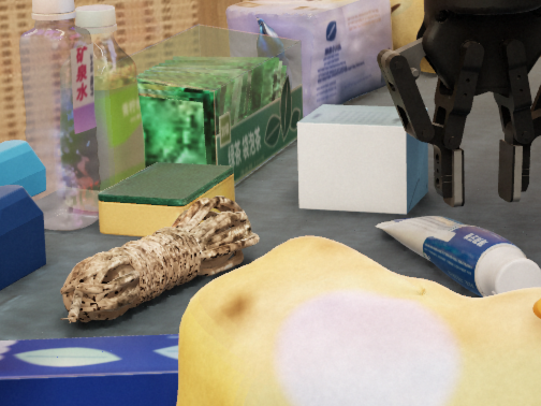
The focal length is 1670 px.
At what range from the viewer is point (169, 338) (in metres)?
0.857

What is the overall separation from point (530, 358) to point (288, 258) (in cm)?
12.6

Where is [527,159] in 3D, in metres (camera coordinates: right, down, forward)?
(0.164, -0.028, 1.068)

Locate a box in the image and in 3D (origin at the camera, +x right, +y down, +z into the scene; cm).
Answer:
[337,159], at (5.0, -3.3, 125.6)

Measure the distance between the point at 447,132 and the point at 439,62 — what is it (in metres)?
0.044

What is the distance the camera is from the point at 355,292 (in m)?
0.738

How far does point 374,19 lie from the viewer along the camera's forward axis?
5.567 ft

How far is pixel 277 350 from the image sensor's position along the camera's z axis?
2.338 ft

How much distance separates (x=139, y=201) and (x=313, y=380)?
52.3cm

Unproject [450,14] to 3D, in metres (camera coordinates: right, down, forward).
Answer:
(0.110, -0.116, 1.026)

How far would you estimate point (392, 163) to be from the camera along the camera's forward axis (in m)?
1.244

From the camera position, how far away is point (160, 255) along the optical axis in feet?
3.468

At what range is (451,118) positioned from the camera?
1042 millimetres

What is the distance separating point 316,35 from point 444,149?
53.8 cm

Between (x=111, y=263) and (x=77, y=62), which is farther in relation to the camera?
(x=77, y=62)

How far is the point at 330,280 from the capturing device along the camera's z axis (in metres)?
0.747

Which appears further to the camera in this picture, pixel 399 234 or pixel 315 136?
pixel 315 136
